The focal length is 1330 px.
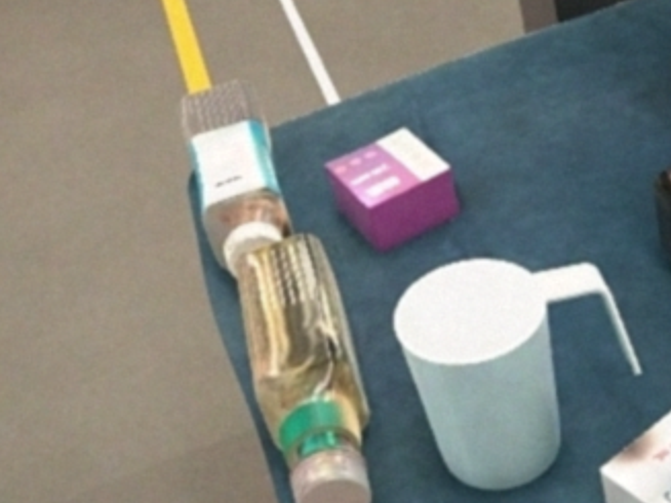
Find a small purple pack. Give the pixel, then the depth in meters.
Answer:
[403,198], 0.890 meters

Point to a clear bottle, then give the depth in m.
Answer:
(282,294), 0.803 m

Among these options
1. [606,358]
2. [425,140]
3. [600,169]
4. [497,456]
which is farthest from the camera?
[425,140]

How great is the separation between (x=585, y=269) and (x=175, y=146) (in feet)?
6.160

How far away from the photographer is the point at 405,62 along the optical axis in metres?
2.544

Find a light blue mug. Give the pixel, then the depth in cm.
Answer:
(505,393), 67.0 cm

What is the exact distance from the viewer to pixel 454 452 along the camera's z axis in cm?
71.0

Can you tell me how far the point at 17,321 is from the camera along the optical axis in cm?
218.8

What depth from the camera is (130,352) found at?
80.88 inches

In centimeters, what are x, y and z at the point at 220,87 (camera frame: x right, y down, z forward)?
(-8.8, -12.6, 101.6)

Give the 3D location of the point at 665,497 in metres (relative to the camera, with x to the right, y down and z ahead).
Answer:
(0.158, 0.118, 0.637)

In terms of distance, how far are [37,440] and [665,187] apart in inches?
53.44

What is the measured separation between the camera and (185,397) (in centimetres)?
194.2

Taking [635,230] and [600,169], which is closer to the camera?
[635,230]

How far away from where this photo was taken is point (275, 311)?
79.2cm

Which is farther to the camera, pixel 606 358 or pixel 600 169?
pixel 600 169

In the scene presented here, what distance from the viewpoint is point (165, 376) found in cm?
198.9

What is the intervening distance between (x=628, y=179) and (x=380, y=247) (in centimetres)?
17.6

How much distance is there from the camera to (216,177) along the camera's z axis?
0.925 metres

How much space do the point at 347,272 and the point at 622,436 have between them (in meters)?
0.243
